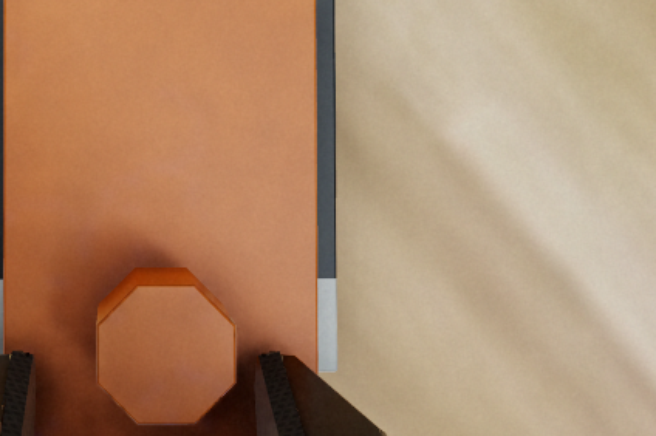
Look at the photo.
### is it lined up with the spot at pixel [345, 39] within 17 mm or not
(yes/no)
no

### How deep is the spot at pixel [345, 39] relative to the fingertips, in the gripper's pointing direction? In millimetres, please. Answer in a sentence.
I'd say 52 mm.

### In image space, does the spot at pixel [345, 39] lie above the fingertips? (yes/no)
Yes.

